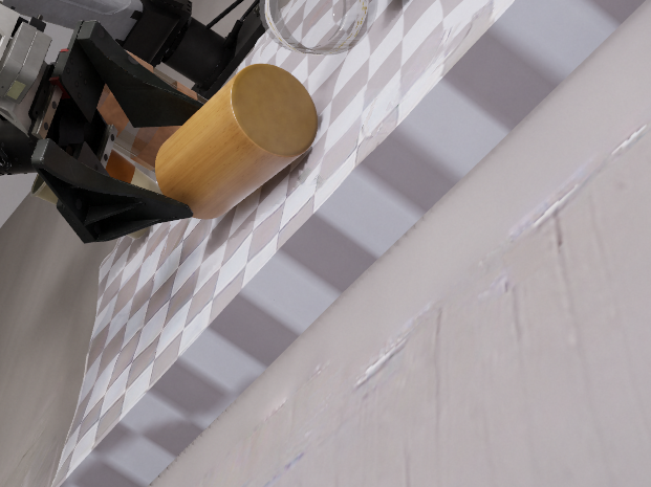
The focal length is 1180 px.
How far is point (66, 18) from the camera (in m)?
1.237
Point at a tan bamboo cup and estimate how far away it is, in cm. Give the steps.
Pixel: (241, 141)
Edges: (201, 106), (270, 179)
Size in the image = sqrt((270 - 201)**2 + (179 - 106)**2) = 100 px
Real size ~ 7.0 cm
Depth = focal length * real size / size in the image = 1180 * 7.0 / 100 = 82.6 cm
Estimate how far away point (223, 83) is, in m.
1.358
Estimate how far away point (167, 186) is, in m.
0.885
